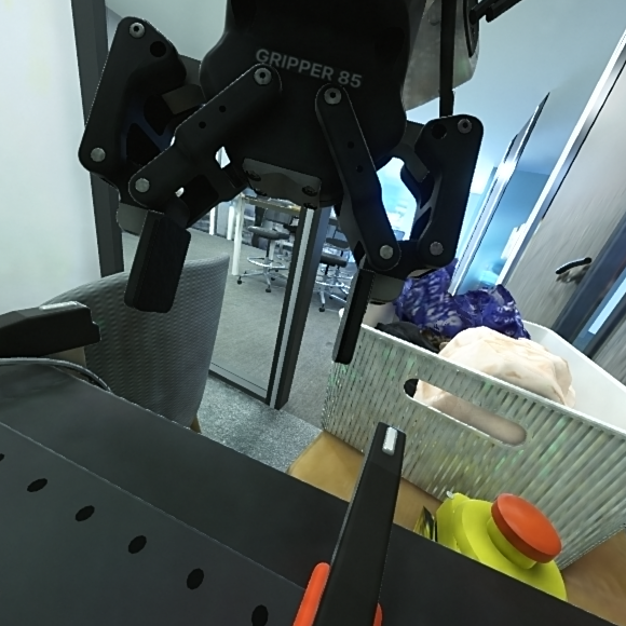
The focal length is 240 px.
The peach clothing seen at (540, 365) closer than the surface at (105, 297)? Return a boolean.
true
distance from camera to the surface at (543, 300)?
116.4 centimeters
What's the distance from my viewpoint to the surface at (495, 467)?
20.4 centimeters
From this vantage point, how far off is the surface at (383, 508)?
9.2 centimeters
